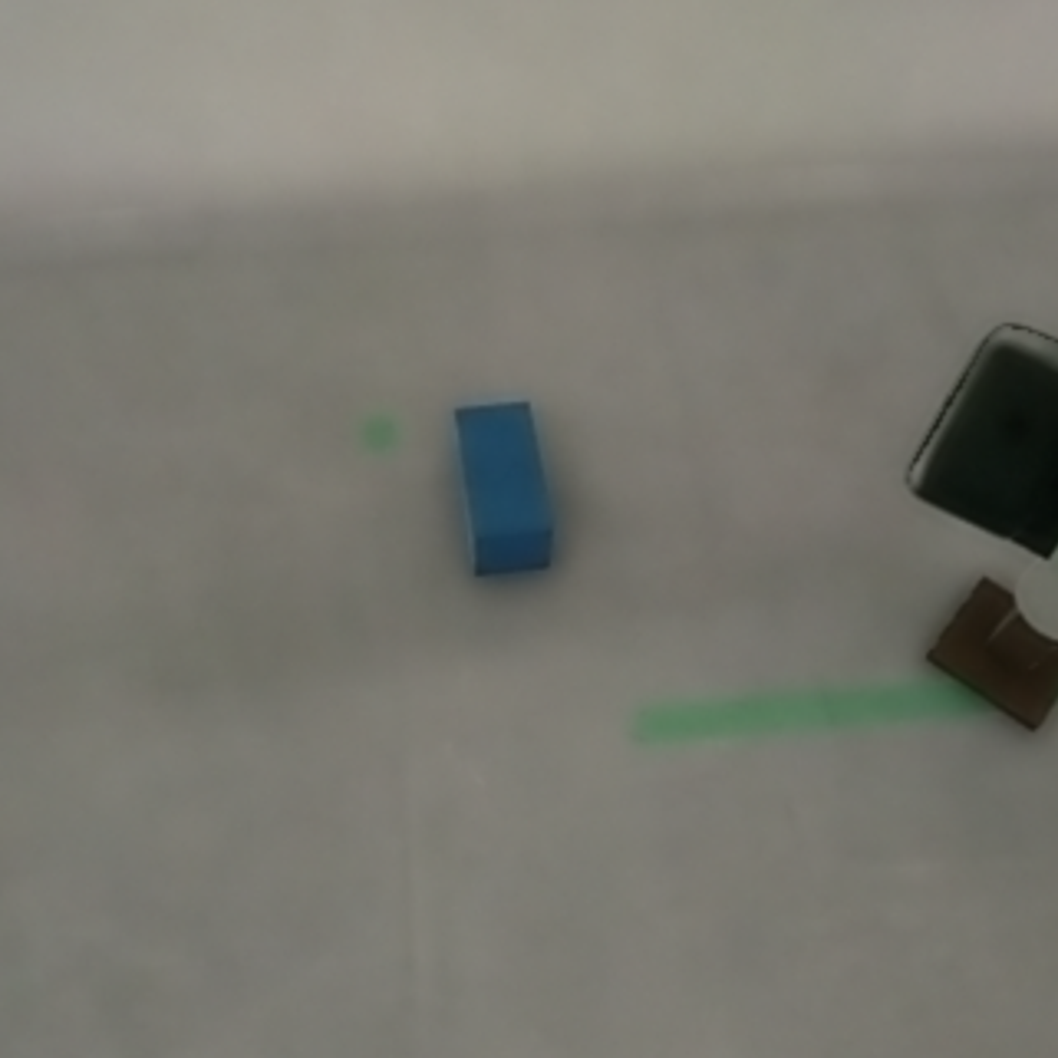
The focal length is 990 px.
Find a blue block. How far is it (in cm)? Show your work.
Pixel: (502, 538)
Endpoints: (492, 405), (516, 572)
Apparent size = sqrt((516 - 492)^2 + (572 - 405)^2) = 169 px
True size: about 8.9 cm
Depth = focal length * true size / apparent size = 990 * 8.9 / 169 = 52.1 cm
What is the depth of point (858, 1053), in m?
0.404
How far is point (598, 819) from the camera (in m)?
0.450
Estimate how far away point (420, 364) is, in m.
0.583
